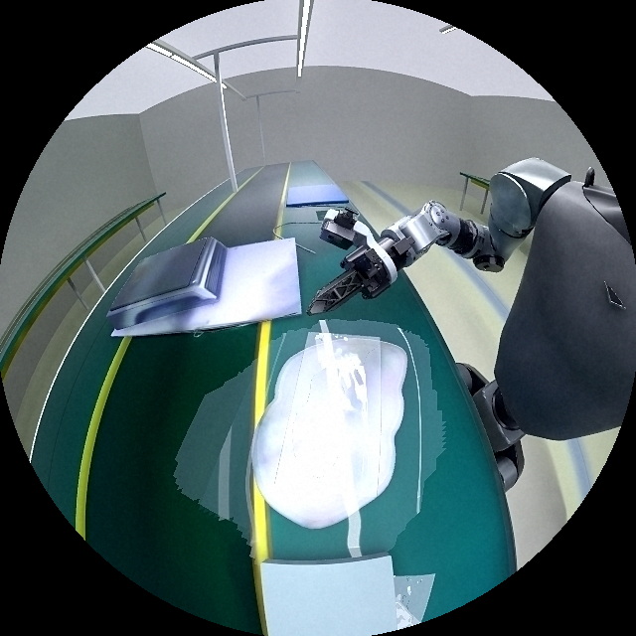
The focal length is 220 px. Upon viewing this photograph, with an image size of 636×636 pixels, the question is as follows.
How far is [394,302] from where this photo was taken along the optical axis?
436 millimetres

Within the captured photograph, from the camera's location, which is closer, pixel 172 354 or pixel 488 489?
pixel 488 489

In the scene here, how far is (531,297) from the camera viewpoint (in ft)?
0.468

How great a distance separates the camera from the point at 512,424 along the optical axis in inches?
9.34

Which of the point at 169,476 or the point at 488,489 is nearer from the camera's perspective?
the point at 488,489

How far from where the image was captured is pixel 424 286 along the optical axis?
1.669m

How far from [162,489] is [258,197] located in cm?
135.2

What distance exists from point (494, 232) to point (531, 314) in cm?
14.9

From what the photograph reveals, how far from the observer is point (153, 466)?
21.8cm

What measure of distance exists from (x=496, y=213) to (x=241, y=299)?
1.575ft

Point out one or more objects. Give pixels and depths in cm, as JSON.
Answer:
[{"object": "blue slab", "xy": [331, 192], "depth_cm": 103.0}, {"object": "white board", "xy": [257, 282], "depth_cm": 49.9}, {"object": "clear plastic bag", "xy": [368, 358], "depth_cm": 32.8}]

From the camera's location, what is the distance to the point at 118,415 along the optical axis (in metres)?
0.269

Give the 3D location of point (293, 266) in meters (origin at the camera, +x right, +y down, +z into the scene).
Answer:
(-0.060, -0.126, 0.537)

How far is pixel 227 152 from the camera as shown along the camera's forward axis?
111.4cm

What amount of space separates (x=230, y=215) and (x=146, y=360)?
82.9 cm

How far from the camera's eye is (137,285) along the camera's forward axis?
440mm

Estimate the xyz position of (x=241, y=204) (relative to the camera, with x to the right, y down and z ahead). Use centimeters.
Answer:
(-42.0, -62.9, 106.8)

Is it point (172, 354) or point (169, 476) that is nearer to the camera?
point (169, 476)
